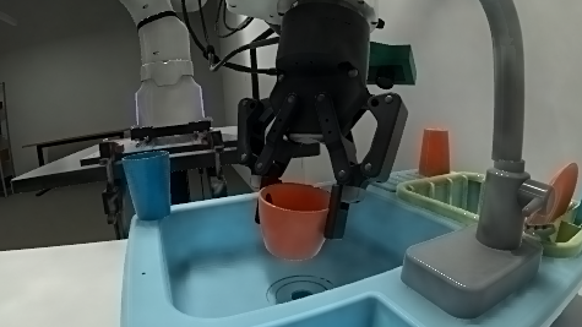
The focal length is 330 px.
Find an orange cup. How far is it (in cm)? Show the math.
Pixel: (293, 230)
Edges: (259, 221), (325, 221)
Size in the image = 325 - 259 = 66 px
Physical size ~ 4.7 cm
Distance from the camera = focal length * physical size / size in the image = 330 * 4.7 / 66 = 23.5 cm
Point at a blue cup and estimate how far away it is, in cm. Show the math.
Pixel: (147, 186)
Edges: (128, 189), (170, 183)
Size in the image = sqrt((170 - 128)**2 + (189 - 183)**2) = 42 px
Physical size ~ 3.5 cm
Distance from the camera = focal length * physical size / size in the image = 330 * 3.5 / 42 = 27.5 cm
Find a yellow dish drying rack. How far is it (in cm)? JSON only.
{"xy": [402, 194], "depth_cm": 27.5}
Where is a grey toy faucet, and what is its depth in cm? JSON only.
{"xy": [496, 261], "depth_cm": 12.6}
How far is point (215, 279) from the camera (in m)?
0.282
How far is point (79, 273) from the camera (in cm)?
38.1
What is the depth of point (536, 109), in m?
0.425
